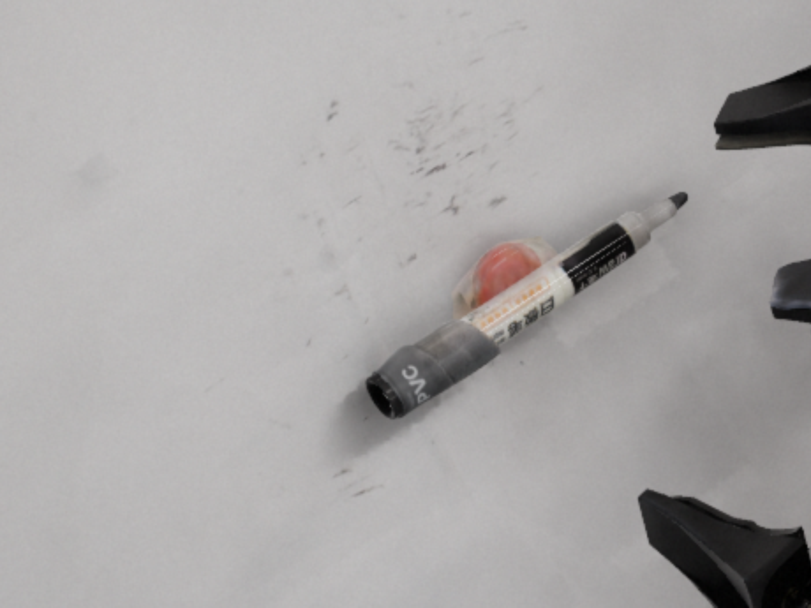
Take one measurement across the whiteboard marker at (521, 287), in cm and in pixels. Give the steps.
Actual span ≈ 3.1 cm
Edges: (492, 247), (543, 316)
Span in pixels = √((543 - 492)² + (316 - 247)²) = 86 px
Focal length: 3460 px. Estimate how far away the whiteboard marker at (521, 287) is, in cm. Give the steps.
Distance = focal length × actual span / span in pixels = 3460 × 3.1 / 86 = 124.7 cm
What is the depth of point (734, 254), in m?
1.285
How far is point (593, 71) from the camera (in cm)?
122.7
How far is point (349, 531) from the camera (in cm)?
123.0
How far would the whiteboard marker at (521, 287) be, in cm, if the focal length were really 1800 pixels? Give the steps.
Distance = focal length × actual span / span in pixels = 1800 × 3.1 / 86 = 64.9 cm
